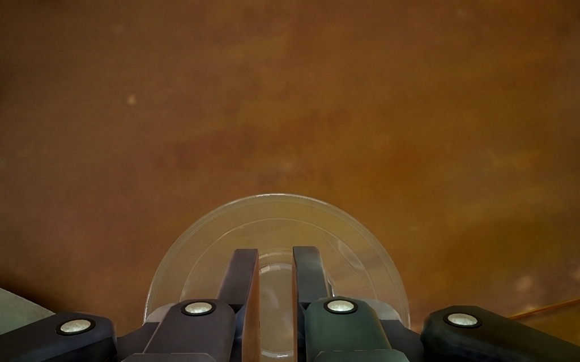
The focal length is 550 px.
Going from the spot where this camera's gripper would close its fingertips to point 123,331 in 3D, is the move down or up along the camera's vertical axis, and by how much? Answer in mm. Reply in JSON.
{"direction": "down", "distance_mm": 20}

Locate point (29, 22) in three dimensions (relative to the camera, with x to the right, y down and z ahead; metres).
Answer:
(-0.089, -0.054, 0.188)

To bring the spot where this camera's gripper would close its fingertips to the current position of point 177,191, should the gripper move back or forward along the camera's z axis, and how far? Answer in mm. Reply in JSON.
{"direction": "forward", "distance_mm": 41}

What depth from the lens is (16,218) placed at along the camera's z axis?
0.579 ft

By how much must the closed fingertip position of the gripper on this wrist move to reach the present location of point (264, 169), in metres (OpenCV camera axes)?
(-0.005, -0.031, 0.043)

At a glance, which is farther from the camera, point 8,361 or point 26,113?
point 26,113

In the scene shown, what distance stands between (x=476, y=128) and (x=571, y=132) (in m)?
0.032

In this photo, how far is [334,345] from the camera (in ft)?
0.255

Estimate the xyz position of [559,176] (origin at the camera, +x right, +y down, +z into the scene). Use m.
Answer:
(0.088, -0.002, 0.180)

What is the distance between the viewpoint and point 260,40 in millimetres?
188

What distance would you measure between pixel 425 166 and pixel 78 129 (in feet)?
0.375

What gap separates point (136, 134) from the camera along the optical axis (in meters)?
0.182

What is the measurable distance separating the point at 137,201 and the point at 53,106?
0.141 ft

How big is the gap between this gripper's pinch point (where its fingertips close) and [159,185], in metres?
0.063

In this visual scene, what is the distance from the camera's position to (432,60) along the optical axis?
0.187 metres

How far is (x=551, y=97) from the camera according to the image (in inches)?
7.28

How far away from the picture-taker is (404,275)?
0.174 metres

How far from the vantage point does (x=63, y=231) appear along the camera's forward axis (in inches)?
6.92

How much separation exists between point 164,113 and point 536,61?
12.6cm

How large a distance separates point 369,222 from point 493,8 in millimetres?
86

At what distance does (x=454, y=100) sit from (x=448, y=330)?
11.8 centimetres

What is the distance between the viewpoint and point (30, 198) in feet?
0.583

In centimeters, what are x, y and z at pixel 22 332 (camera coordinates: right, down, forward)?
(-4.0, 2.3, 8.3)

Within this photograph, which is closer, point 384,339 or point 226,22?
point 384,339

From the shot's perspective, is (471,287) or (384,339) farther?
(471,287)
